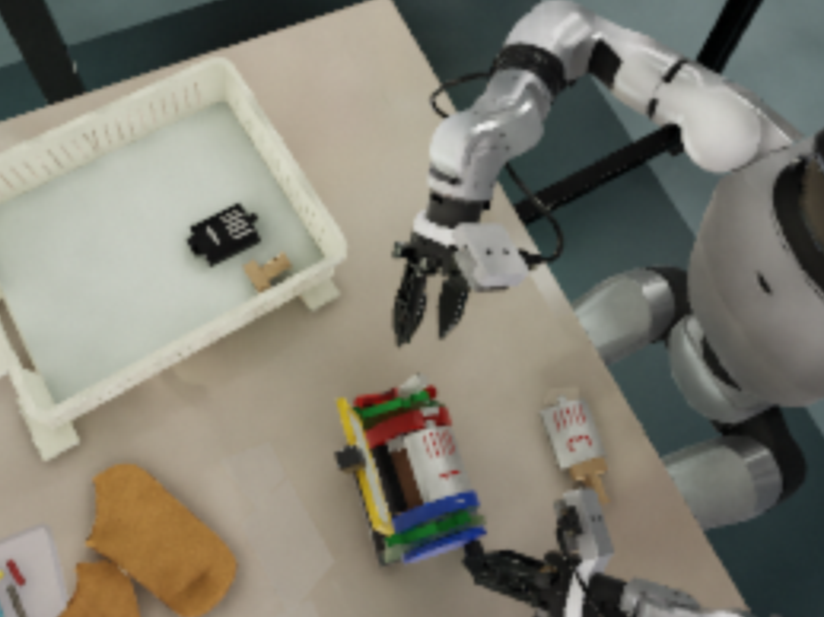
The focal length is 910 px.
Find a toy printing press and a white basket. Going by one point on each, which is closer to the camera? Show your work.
Toy printing press: pixel (377, 421), depth ≈ 82.4 cm
White basket: pixel (116, 240), depth ≈ 97.4 cm
Depths: 82.4 < 97.4
Closer to the camera: toy printing press
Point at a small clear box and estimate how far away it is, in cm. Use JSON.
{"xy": [46, 599], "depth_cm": 84.8}
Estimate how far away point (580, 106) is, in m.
2.08
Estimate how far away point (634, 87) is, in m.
0.85
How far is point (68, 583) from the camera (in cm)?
85.7
